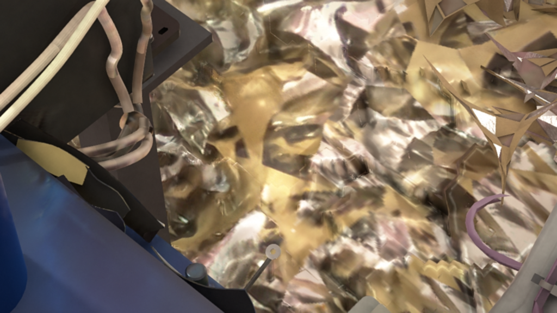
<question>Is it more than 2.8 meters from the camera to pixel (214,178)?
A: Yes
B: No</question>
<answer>B</answer>
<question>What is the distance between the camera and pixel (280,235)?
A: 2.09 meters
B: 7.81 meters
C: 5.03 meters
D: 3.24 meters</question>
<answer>A</answer>
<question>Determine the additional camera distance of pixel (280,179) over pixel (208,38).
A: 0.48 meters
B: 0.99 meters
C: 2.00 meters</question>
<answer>A</answer>
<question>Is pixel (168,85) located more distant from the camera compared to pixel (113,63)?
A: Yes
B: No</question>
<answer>A</answer>
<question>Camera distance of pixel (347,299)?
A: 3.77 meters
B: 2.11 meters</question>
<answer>B</answer>
